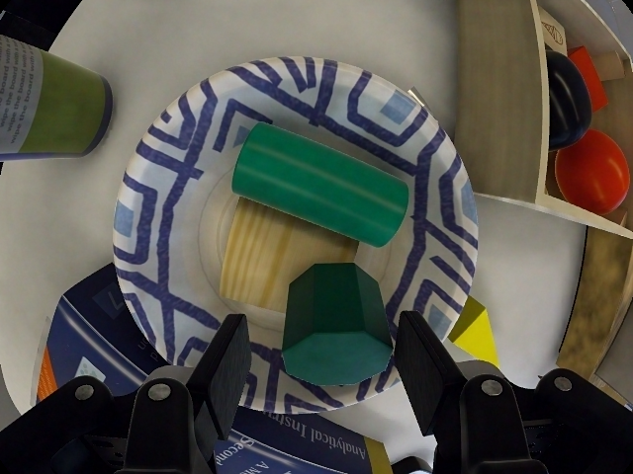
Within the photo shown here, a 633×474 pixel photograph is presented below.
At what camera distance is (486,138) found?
0.310ft

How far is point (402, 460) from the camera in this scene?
183 mm

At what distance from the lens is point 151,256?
0.314 feet

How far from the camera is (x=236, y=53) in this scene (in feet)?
0.33

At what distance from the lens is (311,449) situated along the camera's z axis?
4.81 inches

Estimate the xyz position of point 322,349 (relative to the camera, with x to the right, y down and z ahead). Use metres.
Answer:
(0.002, 0.037, 0.084)

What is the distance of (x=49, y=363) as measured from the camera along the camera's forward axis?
0.08 meters

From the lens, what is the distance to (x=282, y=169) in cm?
8.2

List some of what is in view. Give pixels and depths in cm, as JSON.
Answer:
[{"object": "green octagonal block", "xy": [324, 329], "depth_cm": 8.0}, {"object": "green cylinder block", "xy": [353, 190], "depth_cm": 8.6}]

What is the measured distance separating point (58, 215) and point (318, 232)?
0.523ft

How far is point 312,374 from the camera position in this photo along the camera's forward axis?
94 millimetres

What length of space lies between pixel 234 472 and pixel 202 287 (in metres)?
0.11

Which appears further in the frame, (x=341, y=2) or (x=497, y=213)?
(x=497, y=213)

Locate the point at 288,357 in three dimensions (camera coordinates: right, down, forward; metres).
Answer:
(-0.010, 0.043, 0.087)

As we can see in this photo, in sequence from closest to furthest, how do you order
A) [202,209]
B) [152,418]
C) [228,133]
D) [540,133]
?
[152,418] < [540,133] < [228,133] < [202,209]

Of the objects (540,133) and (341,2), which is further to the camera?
(341,2)

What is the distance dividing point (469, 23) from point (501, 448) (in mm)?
169

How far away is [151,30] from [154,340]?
6.08 inches
